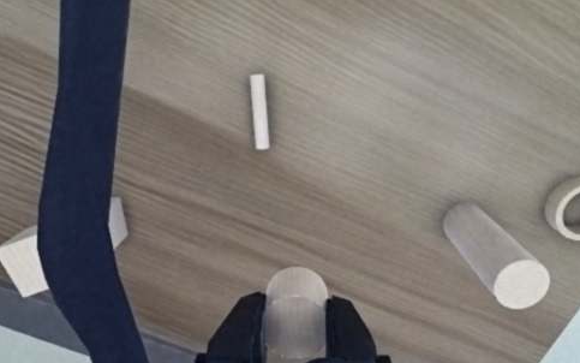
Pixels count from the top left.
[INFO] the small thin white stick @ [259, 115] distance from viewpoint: 29 cm
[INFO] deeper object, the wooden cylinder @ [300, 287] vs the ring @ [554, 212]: the ring
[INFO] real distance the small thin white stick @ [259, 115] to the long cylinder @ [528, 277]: 18 cm
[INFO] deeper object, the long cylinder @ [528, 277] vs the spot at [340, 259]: the spot at [340, 259]
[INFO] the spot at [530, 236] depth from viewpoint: 32 cm
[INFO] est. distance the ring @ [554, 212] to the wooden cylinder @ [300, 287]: 21 cm
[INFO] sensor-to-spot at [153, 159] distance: 31 cm
